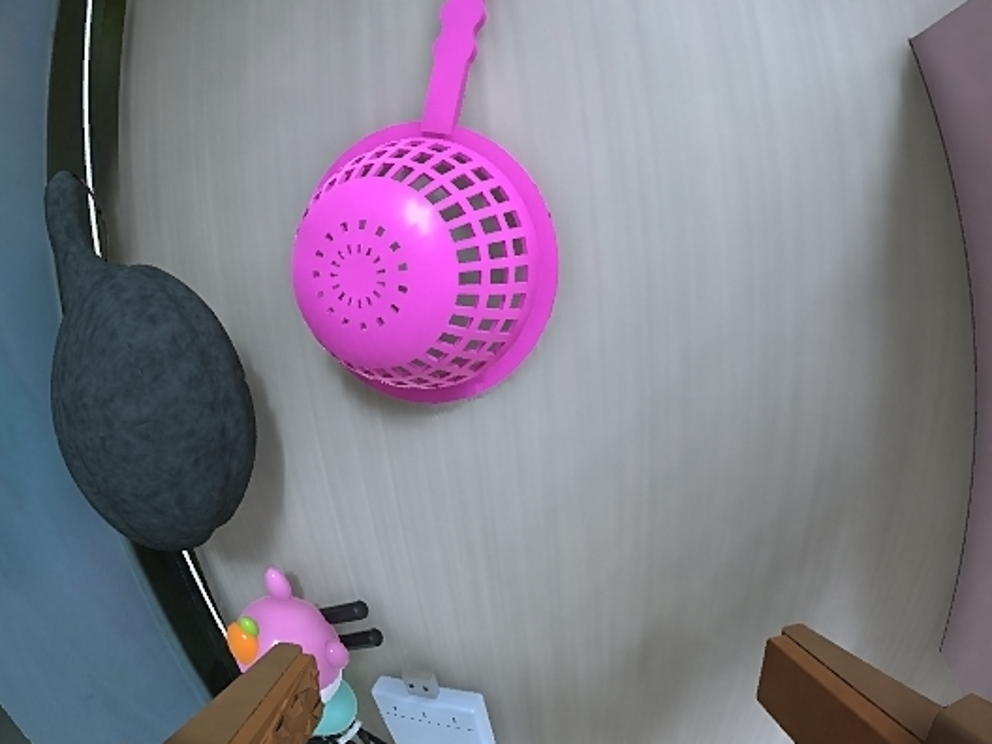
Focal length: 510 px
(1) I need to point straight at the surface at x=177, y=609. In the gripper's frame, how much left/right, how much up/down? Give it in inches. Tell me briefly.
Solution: You'd move 5.9 inches to the left and 2.2 inches down.
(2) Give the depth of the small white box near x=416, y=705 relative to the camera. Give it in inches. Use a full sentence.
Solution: The z-distance from the camera to the small white box near x=416, y=705 is 6.4 inches.
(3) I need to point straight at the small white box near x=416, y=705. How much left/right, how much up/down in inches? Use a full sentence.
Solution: For a straight-on approach to the small white box near x=416, y=705, shift the end effector 1.6 inches to the left and 3.2 inches down.
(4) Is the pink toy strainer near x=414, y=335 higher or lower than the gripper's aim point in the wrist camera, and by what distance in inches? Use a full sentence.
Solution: In the end effector's frame, the pink toy strainer's up/down displacement from the approach line is 2.2 inches up.
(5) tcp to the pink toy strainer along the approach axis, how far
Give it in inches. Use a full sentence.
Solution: Along the gripper's pointing direction, the pink toy strainer lies ahead of the fingertips by 1.5 inches.
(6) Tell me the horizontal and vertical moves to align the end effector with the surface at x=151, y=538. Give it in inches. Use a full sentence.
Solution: Pointing the fingers straight at the surface at x=151, y=538 calls for a shift of 4.3 inches to the left and 0.0 inches up.
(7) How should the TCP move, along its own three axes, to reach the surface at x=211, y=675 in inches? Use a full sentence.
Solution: In the end effector's own frame, reaching the surface at x=211, y=675 takes a move of 5.7 inches to the left, 3.8 inches down and 5.1 inches forward.
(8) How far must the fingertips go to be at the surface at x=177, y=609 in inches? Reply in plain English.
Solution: Straight-line range from the fingertips to the surface at x=177, y=609: 7.8 inches.
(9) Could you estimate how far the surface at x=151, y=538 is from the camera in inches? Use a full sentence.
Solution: Along the camera's viewing axis, the surface at x=151, y=538 is 4.6 inches out.
